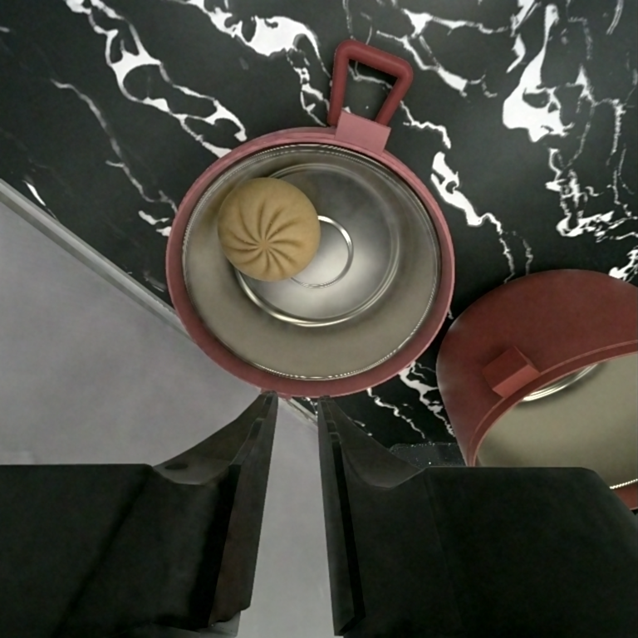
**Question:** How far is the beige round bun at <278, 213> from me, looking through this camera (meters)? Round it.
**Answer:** 0.17 m

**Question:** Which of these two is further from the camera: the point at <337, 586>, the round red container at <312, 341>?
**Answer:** the round red container at <312, 341>

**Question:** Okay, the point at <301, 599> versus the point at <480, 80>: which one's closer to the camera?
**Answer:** the point at <480, 80>

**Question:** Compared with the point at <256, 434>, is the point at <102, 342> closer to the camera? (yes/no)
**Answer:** no

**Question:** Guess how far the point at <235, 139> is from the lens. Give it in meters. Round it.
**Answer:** 0.18 m

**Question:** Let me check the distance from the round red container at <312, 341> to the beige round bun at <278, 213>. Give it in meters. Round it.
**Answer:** 0.10 m

